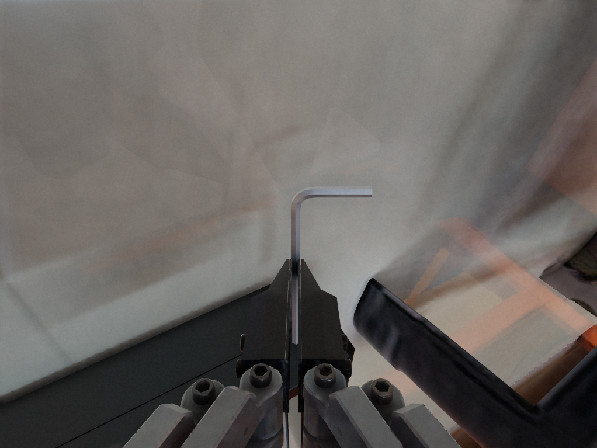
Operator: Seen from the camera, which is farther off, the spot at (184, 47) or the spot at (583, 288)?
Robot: The spot at (583, 288).
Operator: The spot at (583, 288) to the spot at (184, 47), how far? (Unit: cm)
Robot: 52.1 cm.
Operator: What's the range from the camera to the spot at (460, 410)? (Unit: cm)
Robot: 23.8 cm.
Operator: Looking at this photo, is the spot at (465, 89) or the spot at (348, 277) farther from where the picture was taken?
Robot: The spot at (348, 277).
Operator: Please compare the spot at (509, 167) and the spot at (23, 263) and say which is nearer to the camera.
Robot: The spot at (23, 263).
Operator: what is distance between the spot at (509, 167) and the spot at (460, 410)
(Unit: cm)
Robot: 16.0 cm.
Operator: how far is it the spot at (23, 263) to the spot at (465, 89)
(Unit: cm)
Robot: 20.5 cm.
